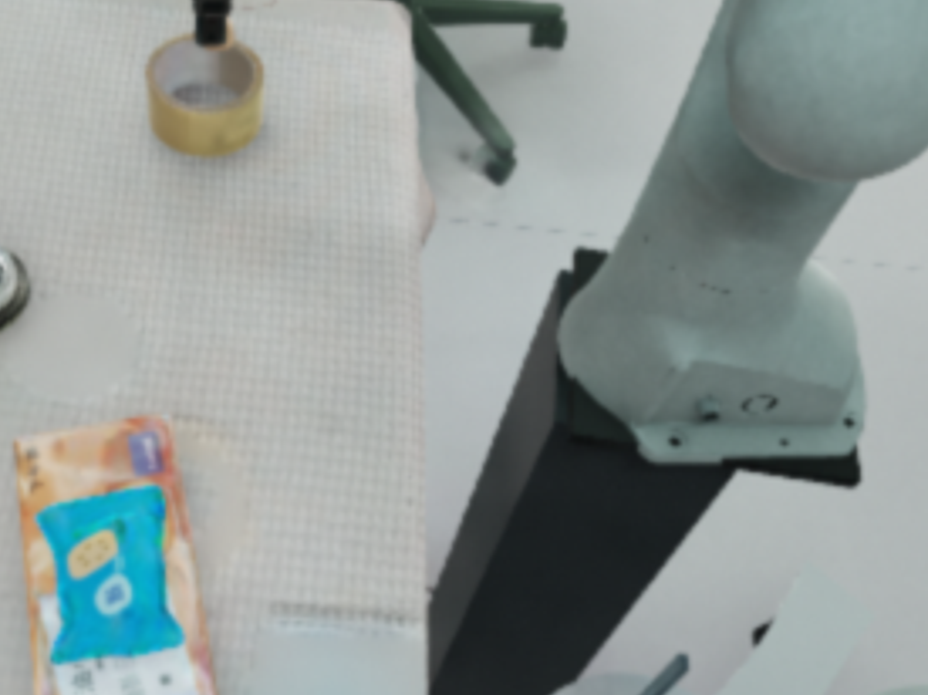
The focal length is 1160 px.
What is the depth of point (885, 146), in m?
0.507
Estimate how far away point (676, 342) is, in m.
0.743
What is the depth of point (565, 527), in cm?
94.2
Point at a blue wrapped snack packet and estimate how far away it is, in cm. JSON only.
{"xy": [96, 541], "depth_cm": 67.2}
